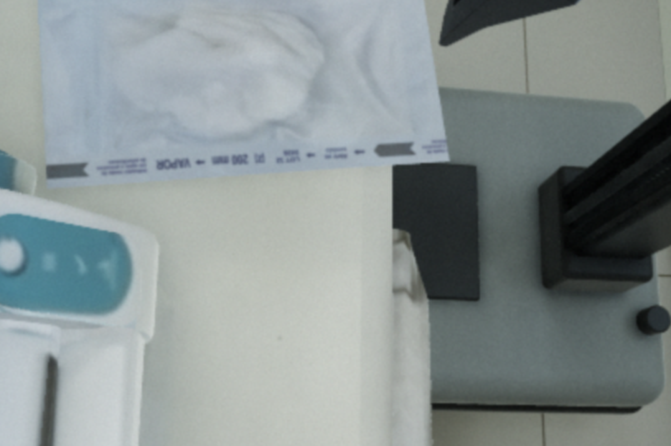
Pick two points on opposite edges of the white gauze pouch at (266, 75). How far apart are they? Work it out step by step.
True size ≈ 18.0 cm
Opposite edges: (41, 90), (433, 64)
Size in pixels = sqrt((433 - 41)^2 + (90 - 64)^2) = 393 px
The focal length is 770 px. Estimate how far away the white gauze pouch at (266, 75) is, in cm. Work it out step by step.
Depth = focal length * true size / size in pixels = 770 * 18.0 / 393 = 35.3 cm
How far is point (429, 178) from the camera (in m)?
1.086
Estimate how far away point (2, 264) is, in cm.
22.6
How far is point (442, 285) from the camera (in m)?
1.055
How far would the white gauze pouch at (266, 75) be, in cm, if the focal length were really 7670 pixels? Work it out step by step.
Depth = focal length * true size / size in pixels = 7670 * 18.0 / 393 = 351.3 cm
